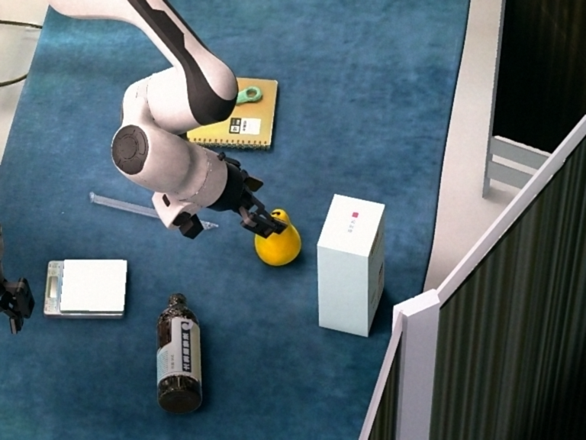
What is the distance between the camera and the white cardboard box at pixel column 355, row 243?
About 11.1 feet.
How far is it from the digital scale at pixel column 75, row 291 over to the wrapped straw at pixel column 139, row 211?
About 0.6 feet.
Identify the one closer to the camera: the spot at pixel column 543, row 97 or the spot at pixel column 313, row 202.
The spot at pixel column 313, row 202.
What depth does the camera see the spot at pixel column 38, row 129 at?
About 12.5 feet.
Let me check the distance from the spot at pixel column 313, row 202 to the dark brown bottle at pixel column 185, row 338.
About 1.2 feet.
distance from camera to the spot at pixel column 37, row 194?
About 12.2 feet.
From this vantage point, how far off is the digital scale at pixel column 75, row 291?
About 11.7 feet.
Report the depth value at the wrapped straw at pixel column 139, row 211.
About 12.1 feet.
